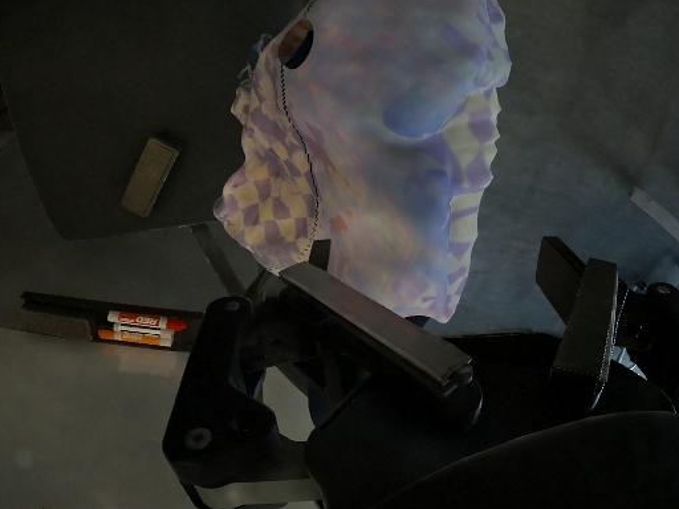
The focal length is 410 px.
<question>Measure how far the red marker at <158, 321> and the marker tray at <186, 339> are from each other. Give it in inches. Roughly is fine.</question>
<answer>It comes to 3 in.</answer>
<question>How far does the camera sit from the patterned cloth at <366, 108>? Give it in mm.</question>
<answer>Looks like 156 mm.</answer>
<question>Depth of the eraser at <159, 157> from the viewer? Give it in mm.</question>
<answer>550 mm or so.</answer>
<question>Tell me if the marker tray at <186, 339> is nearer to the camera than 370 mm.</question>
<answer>no</answer>
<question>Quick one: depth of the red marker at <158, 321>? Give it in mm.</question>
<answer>568 mm or so.</answer>
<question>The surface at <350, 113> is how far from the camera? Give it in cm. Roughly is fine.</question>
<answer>Somewhere near 16 cm.</answer>
